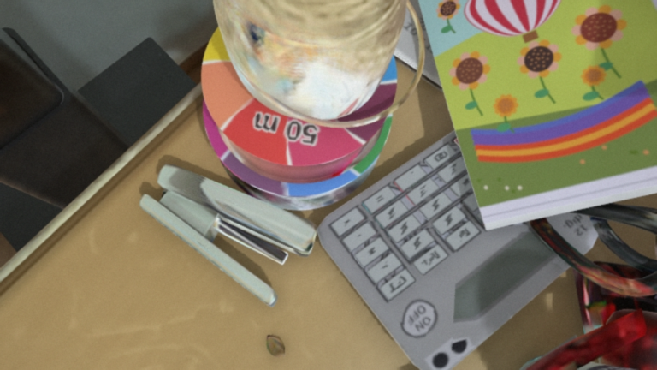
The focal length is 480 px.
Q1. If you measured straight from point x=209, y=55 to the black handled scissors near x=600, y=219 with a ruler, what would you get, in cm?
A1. It comes to 27 cm.

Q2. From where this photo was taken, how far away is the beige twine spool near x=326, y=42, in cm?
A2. Somewhere near 21 cm.

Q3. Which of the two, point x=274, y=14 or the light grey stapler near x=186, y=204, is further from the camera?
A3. That would be the light grey stapler near x=186, y=204.

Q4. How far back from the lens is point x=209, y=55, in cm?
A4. About 29 cm from the camera.

